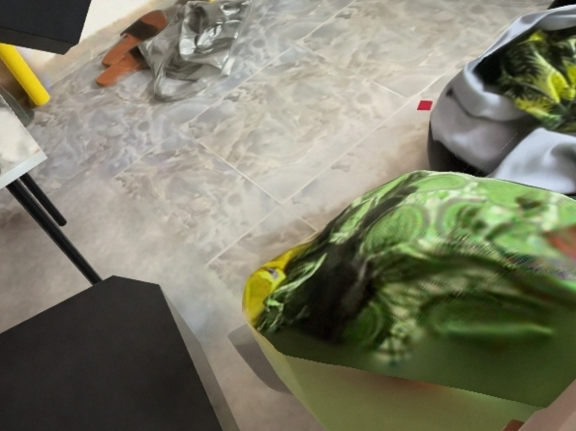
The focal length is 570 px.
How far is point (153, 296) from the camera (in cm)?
87.7
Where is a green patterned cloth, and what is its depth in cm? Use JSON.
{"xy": [382, 338], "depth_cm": 57.9}
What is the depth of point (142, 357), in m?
0.821
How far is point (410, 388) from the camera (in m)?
0.569
